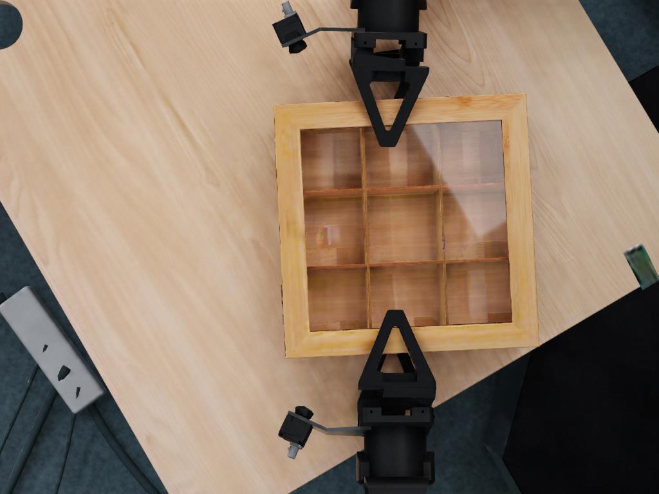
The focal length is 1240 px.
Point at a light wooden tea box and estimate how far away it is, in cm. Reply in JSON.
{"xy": [362, 240], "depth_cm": 111.6}
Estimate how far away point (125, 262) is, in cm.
122.4
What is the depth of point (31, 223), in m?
1.23
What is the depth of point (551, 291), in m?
1.22
